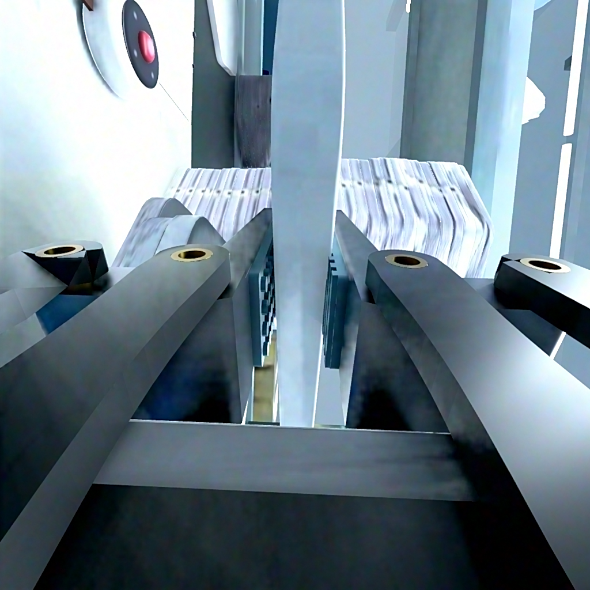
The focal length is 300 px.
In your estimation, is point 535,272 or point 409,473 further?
point 535,272

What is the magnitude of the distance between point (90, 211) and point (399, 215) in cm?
30.8

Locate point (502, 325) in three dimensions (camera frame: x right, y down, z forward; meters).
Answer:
(0.020, 0.003, 0.029)

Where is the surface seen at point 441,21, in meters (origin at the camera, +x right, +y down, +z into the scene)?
(0.332, -0.623, 0.692)

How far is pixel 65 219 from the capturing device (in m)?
0.247

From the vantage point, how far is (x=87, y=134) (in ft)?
0.878

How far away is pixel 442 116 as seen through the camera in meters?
0.664

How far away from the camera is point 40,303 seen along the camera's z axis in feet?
0.123

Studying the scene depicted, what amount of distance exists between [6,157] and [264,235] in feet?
0.740

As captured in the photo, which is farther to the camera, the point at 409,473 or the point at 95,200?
the point at 95,200

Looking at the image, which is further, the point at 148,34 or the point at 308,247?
the point at 148,34

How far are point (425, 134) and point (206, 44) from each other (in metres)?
0.529

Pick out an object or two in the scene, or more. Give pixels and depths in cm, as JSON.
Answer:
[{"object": "dark conveyor belt", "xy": [215, 85], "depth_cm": 63.5}]

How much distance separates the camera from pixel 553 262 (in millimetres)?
46

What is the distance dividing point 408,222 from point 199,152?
0.410m

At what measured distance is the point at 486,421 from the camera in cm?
1.9

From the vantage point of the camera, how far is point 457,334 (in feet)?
0.091

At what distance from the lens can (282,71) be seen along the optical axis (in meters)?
0.053
